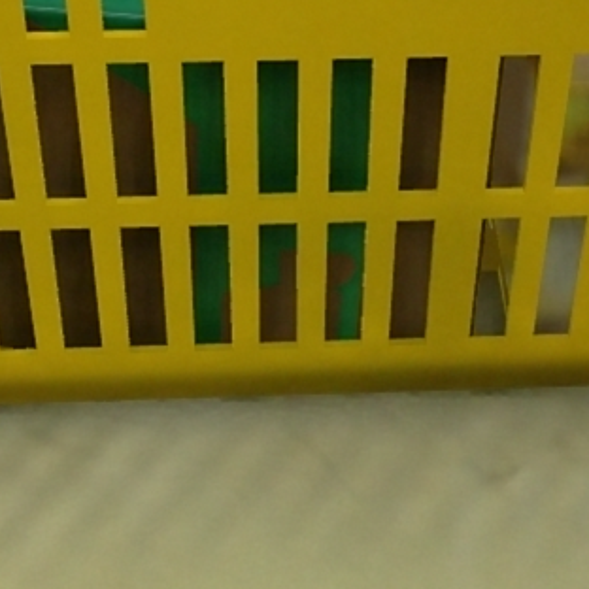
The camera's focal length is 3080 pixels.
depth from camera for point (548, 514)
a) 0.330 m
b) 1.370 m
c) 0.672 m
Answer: c
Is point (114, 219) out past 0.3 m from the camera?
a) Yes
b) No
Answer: a
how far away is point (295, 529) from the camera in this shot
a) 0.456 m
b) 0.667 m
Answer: b
